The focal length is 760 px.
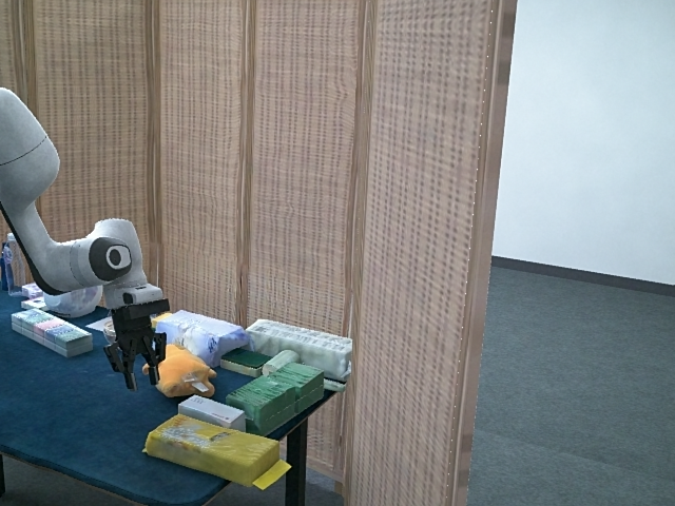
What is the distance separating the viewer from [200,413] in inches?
60.96

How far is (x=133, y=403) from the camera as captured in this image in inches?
66.84

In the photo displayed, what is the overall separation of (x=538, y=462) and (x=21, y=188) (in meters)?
2.321

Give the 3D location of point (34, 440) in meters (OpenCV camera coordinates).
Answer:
(-0.610, 0.376, 1.527)

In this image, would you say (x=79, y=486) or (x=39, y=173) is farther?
(x=79, y=486)

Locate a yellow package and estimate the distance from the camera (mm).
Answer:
[235, 449], 1425 mm

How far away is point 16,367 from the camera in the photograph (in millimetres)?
1850

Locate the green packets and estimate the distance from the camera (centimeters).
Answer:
(308,378), 170.2 centimeters

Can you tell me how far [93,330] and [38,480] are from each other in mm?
940

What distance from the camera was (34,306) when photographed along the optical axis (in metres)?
2.212

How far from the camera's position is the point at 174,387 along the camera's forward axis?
166.7 centimetres

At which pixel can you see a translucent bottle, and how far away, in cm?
(12,267), 230.1 cm

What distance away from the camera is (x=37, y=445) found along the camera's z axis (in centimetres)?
150.8

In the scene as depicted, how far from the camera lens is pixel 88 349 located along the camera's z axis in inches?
76.93

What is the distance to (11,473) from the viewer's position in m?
2.741

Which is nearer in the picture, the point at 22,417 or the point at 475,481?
the point at 22,417

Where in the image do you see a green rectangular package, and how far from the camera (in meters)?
(265, 431), 1.572 meters

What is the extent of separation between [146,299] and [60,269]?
0.556 ft

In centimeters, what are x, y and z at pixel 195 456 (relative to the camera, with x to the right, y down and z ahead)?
(-26.8, 38.5, 143.4)

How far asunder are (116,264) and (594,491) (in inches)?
82.49

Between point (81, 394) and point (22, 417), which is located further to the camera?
point (81, 394)
